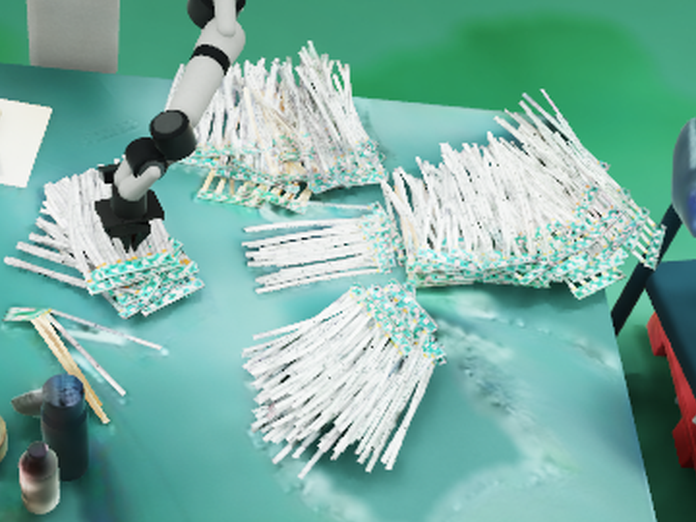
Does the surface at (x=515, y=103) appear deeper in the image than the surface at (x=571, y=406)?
yes
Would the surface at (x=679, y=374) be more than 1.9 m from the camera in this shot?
yes
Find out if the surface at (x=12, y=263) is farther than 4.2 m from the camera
no
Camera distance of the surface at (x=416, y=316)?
2.00 m
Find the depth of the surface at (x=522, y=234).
2.19 m
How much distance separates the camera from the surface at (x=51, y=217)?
2.15 m
